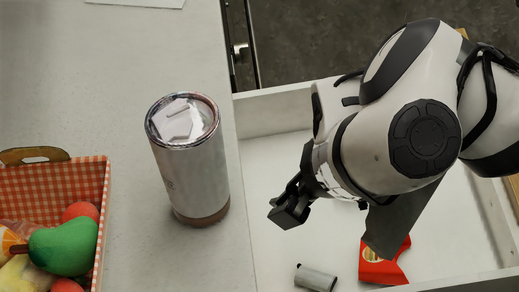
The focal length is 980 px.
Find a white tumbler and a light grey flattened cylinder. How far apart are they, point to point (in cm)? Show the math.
White tumbler: pixel (183, 167), depth ≈ 112.9 cm
Light grey flattened cylinder: pixel (320, 278), depth ≈ 133.2 cm
Difference in the image plane ≈ 23.0 cm
Depth difference = 133.2 − 112.9 = 20.3 cm
Straight-line distance = √(difference in the image plane² + depth difference²) = √(23.0² + 20.3²) = 30.7 cm
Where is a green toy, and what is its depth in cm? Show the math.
Position in the image: (63, 252)
Edge pixels: (50, 228), (65, 276)
Size in pixels = √((65 − 50)² + (276 − 228)²) = 50 px
True size ≈ 5.8 cm
Distance = focal length × true size ÷ size in pixels = 980 × 5.8 ÷ 50 = 113.7 cm
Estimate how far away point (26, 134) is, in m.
1.37
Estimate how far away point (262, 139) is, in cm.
152.9
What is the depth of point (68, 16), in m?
1.52
